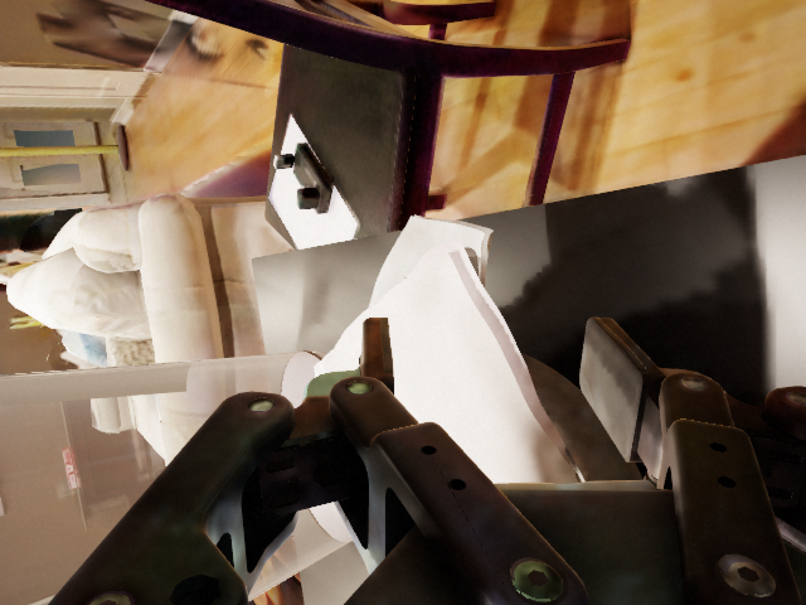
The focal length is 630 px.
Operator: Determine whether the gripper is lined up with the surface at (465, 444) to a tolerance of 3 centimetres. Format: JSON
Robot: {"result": false}
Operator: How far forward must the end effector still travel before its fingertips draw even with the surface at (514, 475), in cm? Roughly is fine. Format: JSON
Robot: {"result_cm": 1}
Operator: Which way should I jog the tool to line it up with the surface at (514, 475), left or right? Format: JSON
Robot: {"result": "right"}
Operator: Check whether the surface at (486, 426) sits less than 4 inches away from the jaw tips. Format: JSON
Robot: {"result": true}
